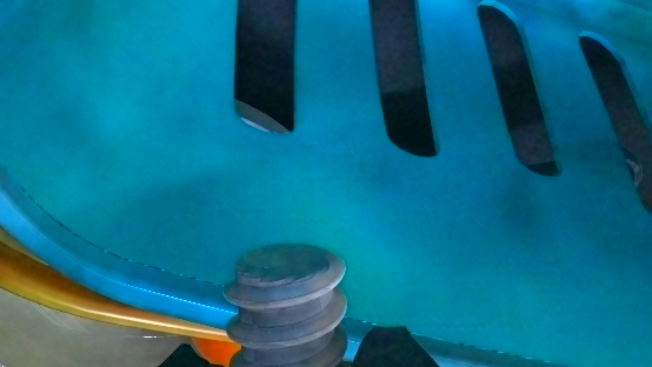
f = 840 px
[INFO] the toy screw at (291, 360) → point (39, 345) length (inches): 8.7
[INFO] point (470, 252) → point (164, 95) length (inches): 2.5
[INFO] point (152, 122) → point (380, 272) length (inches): 1.9
